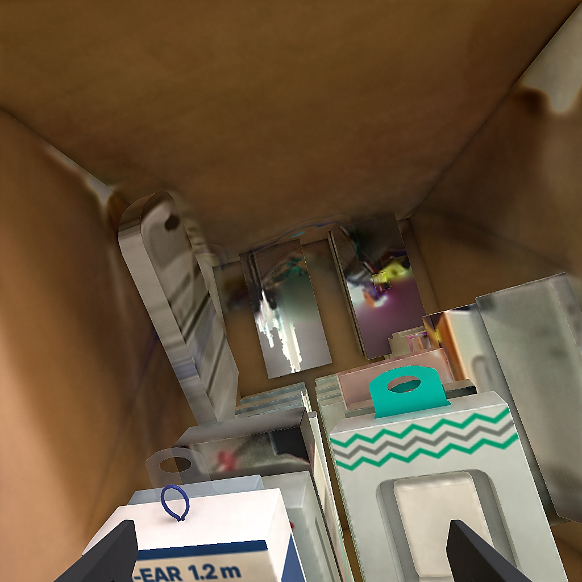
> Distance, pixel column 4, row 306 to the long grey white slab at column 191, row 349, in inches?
Best guess: 4.4 in.
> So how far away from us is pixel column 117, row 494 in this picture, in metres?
Around 0.193 m.
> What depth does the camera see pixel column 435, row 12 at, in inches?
That's 7.3 in.
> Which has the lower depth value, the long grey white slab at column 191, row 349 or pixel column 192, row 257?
the long grey white slab at column 191, row 349
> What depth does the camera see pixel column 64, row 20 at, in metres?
0.148 m from the camera.
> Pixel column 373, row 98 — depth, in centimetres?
It's roughly 24.3 cm from the lens.
